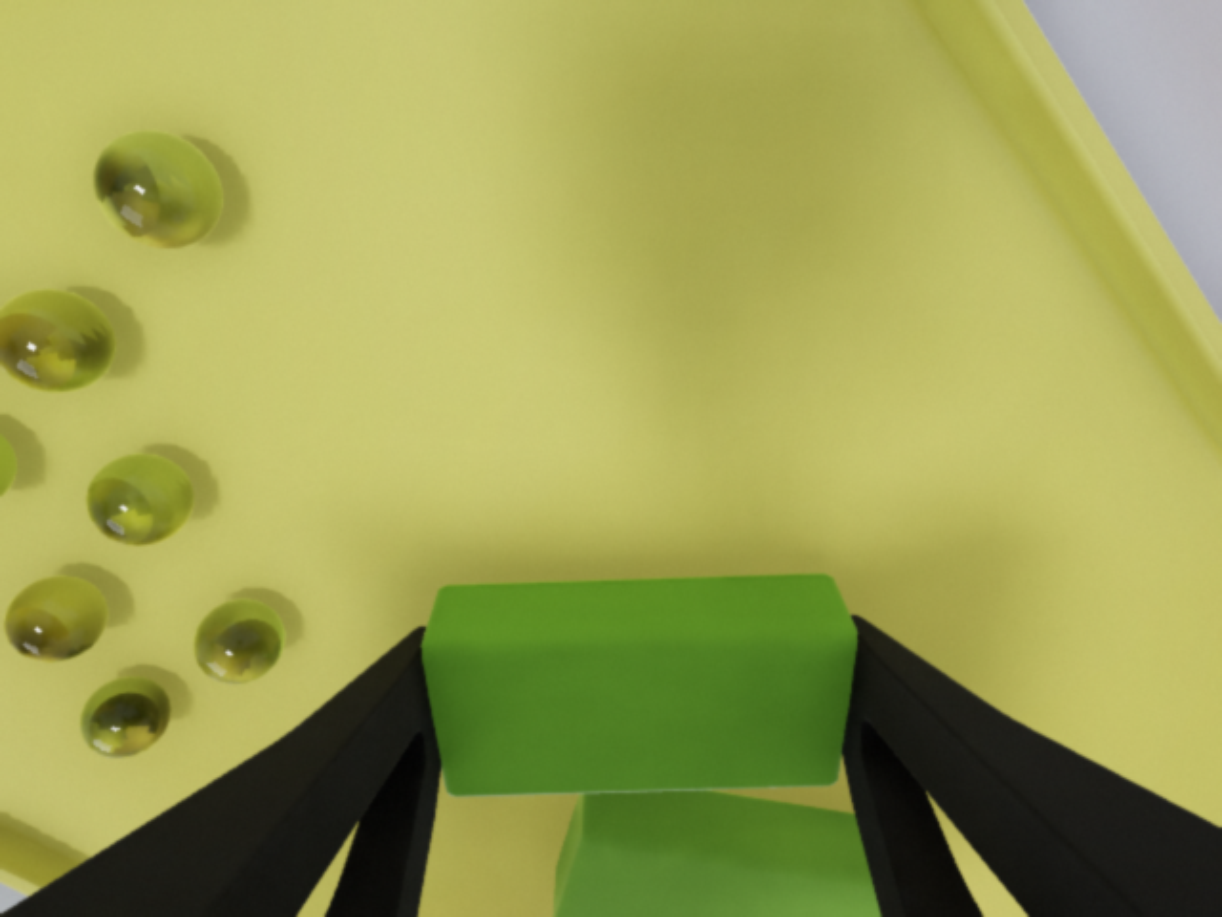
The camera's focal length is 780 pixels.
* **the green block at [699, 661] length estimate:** 6 cm
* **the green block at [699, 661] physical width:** 3 cm
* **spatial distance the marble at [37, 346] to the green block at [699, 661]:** 9 cm
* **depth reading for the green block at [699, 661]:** 10 cm
